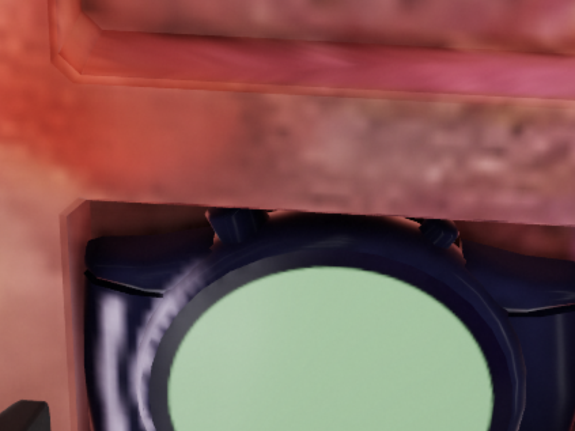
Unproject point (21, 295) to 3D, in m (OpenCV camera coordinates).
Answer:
(-0.027, 0.008, 0.126)

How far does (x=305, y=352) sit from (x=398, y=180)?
0.023m

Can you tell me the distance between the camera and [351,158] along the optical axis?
116 mm

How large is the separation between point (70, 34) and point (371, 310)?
1.62 inches

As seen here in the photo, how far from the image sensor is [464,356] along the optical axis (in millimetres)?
128

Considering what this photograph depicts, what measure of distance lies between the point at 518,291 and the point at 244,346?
2.9 centimetres

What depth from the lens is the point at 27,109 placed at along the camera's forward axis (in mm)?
115

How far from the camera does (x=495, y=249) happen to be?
0.130 metres

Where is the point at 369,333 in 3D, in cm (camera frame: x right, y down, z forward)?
(0.8, 1.2, 12.7)

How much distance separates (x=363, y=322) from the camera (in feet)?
0.415

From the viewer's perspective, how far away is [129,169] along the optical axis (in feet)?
0.386

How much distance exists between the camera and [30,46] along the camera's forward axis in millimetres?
112

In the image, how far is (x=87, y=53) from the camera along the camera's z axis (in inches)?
4.63

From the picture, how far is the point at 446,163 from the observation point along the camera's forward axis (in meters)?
0.116

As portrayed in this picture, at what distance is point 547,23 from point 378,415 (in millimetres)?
45

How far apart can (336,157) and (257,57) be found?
13mm

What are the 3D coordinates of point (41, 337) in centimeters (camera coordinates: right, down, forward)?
(-2.6, 1.3, 12.8)
